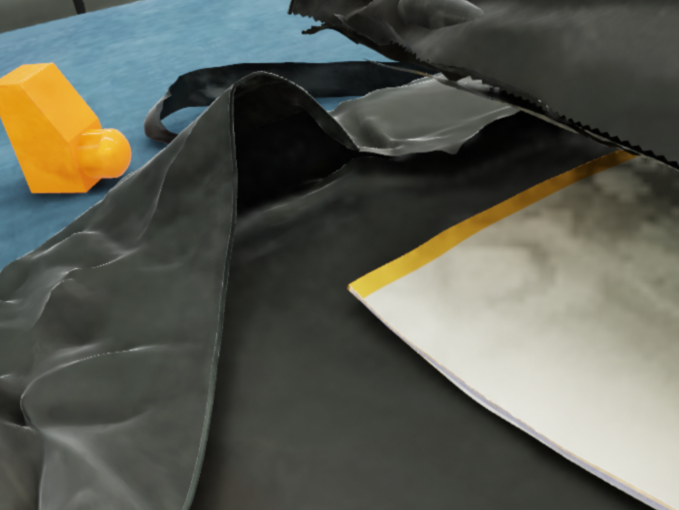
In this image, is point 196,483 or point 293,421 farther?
point 293,421

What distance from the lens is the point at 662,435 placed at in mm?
199

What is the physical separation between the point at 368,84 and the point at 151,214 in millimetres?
207

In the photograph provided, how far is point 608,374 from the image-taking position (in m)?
0.222

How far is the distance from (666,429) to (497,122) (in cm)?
23.4

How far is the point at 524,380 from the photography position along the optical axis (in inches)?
8.94

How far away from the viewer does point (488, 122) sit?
1.176ft

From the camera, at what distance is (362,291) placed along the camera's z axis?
10.58 inches

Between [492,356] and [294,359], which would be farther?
[294,359]

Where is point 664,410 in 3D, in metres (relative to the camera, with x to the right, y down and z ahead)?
(0.086, 0.041, 0.206)

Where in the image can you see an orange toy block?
[51,158]

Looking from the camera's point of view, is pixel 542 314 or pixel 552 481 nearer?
pixel 552 481

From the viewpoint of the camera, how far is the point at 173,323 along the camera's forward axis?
0.861 feet

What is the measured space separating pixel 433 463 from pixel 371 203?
143 millimetres

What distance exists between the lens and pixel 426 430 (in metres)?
0.225

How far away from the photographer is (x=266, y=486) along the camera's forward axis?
21.7cm

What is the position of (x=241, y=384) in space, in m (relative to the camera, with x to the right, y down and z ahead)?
(-0.032, 0.042, 0.253)

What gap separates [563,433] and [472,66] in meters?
0.104
